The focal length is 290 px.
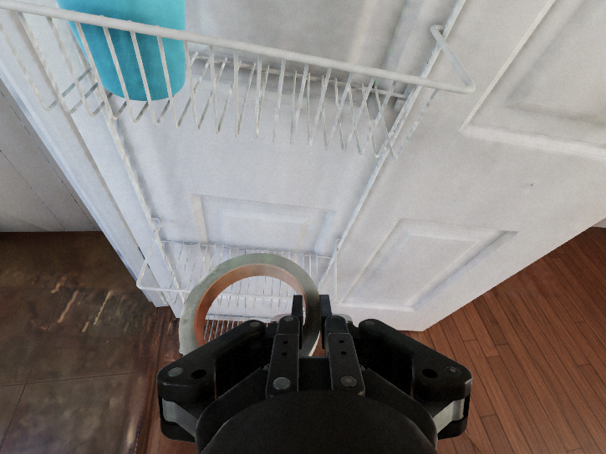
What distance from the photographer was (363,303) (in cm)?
76.4

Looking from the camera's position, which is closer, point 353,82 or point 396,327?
point 353,82

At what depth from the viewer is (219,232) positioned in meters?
0.51

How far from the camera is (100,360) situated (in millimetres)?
765

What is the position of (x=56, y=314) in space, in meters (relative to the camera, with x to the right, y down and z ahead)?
(-0.683, 0.242, 0.812)

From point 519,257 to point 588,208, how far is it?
150 millimetres

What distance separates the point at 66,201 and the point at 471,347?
1.36 meters

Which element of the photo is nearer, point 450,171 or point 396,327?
point 450,171

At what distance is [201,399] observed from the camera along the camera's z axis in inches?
4.51

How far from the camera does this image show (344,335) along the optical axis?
0.459ft

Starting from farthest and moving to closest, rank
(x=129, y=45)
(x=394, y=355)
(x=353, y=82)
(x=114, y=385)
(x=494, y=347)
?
(x=494, y=347) > (x=114, y=385) > (x=353, y=82) > (x=129, y=45) > (x=394, y=355)

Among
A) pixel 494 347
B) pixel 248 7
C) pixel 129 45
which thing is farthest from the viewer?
pixel 494 347

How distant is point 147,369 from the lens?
77.1cm

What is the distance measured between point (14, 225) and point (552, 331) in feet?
6.11

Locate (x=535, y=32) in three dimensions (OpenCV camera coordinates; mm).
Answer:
(212, -178, 256)

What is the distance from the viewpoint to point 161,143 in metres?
0.35

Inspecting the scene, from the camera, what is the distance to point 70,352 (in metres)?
0.76

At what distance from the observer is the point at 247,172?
15.15 inches

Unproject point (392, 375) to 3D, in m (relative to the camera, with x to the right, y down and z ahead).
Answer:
(0.045, 0.074, 0.143)

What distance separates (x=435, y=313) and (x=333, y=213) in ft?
1.78

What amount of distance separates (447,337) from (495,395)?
19.8 cm

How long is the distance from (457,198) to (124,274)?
0.95m

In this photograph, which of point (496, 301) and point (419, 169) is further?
point (496, 301)
